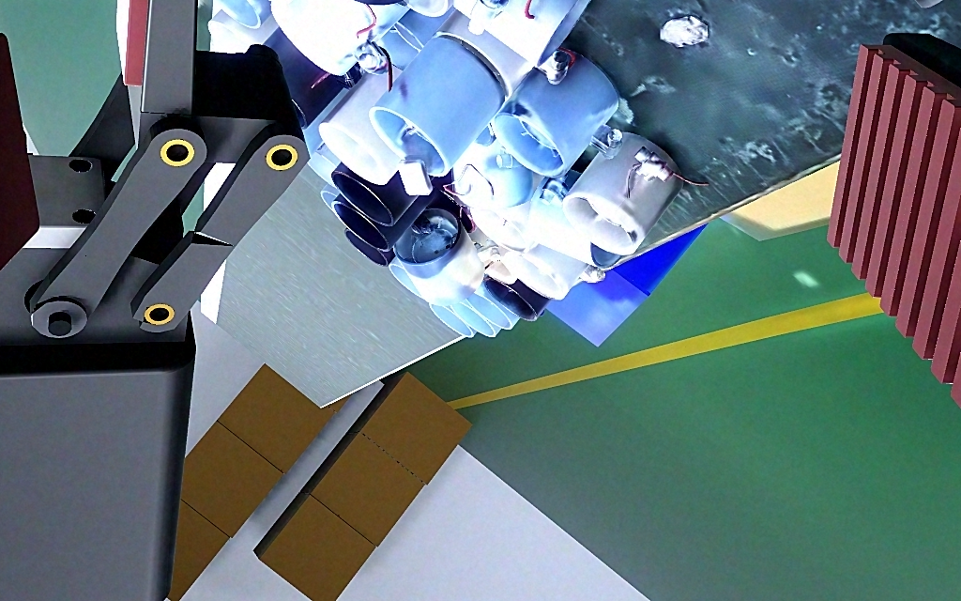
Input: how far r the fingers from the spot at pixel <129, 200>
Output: approximately 10.0 centimetres
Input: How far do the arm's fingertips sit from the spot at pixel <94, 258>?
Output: approximately 11.2 centimetres
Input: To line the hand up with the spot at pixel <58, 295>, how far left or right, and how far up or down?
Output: left by 7.8 centimetres and down by 5.8 centimetres
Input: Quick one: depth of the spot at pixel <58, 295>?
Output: approximately 21.2 centimetres
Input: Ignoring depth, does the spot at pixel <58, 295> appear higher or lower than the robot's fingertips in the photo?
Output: lower
